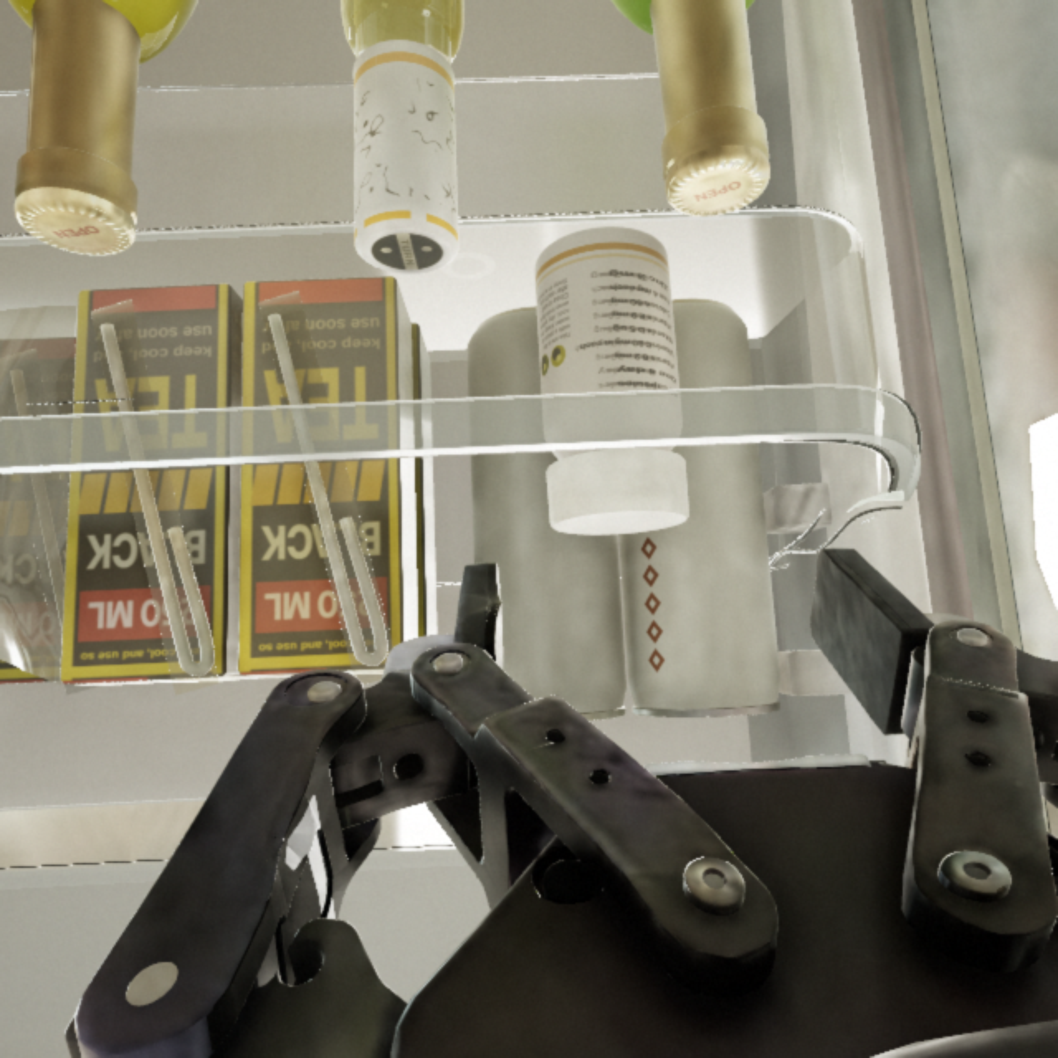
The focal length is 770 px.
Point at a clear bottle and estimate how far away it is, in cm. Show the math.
Pixel: (389, 78)
Edge pixels: (353, 137), (455, 137)
Span in pixels = 455 - 353 = 102 px
True span ≈ 2.8 cm
Depth = focal length × true span / span in pixels = 770 × 2.8 / 102 = 21.1 cm
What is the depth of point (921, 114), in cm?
38.5
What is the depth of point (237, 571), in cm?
25.6
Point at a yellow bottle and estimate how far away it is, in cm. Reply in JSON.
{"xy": [76, 38], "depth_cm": 21.1}
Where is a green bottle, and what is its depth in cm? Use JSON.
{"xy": [706, 90], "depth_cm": 20.8}
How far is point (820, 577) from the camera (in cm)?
16.2
